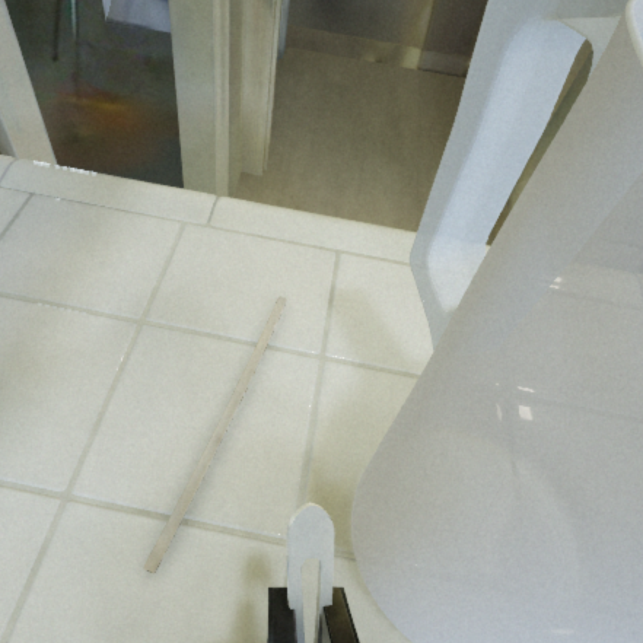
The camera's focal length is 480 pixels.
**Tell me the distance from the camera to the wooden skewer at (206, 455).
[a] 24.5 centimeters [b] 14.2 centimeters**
[a]

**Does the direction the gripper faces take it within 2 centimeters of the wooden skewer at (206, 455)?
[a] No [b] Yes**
[a]

